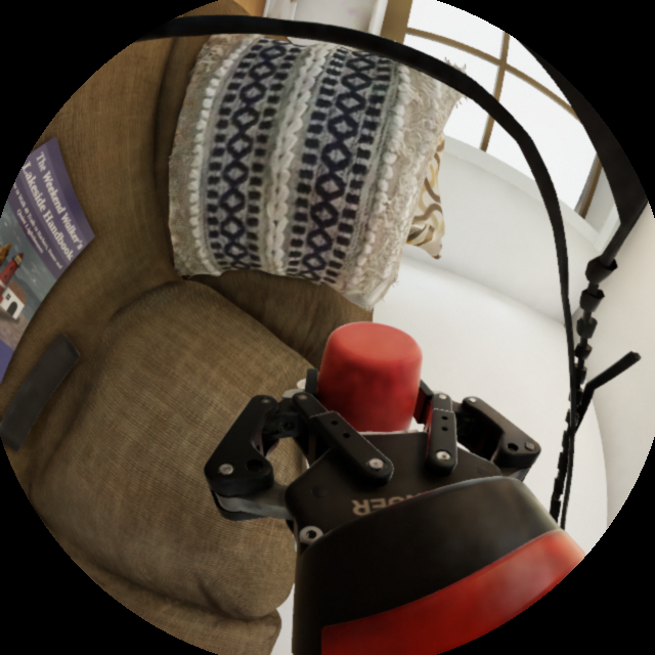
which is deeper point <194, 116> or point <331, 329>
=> point <331, 329>
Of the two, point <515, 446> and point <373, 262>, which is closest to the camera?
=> point <515, 446>
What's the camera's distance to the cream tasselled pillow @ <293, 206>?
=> approx. 297 millimetres
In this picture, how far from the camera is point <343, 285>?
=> approx. 383 millimetres
